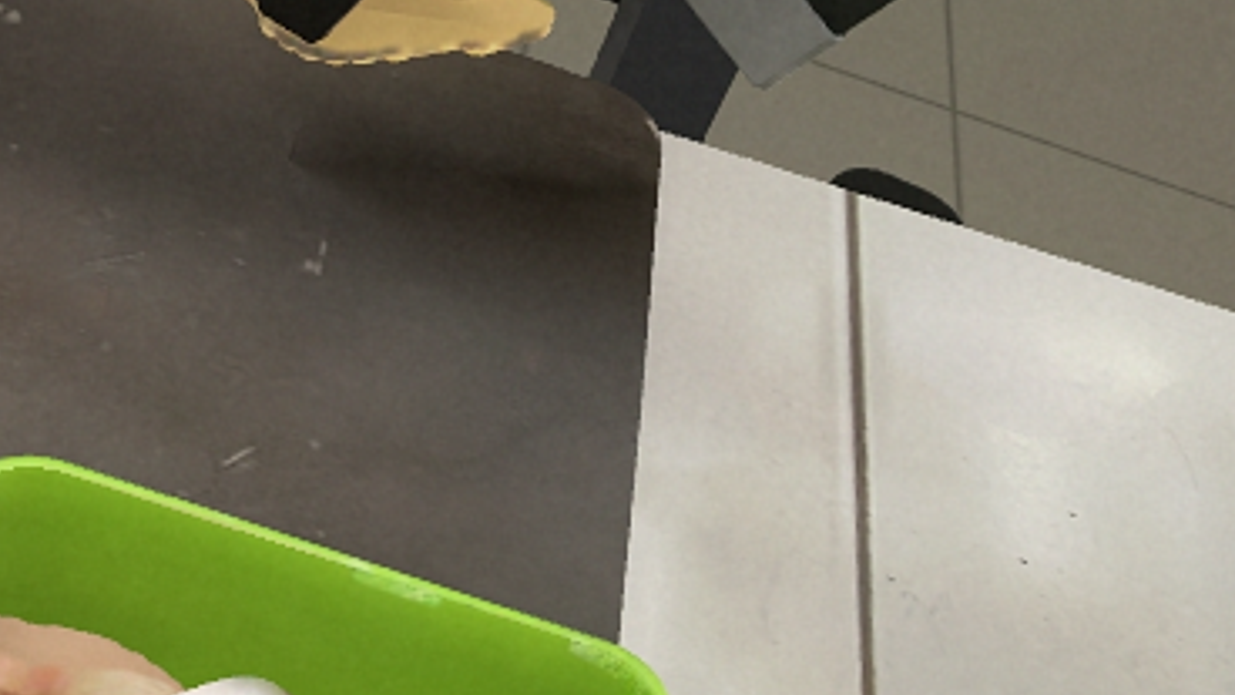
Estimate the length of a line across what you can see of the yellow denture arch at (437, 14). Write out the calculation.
Real size ≈ 6.8 cm
Endpoints: (262, 29), (550, 5)
Apparent size = √((550 − 262)² + (29 − 5)²) = 289 px
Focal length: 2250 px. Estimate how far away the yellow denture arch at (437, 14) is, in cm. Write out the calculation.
Depth = focal length × real size / apparent size = 2250 × 6.8 / 289 = 52.9 cm
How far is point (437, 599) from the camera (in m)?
0.428
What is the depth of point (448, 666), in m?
0.441
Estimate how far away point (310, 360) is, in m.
0.540
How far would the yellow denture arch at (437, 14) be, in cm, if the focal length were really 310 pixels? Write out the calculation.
Depth = focal length × real size / apparent size = 310 × 6.8 / 289 = 7.3 cm
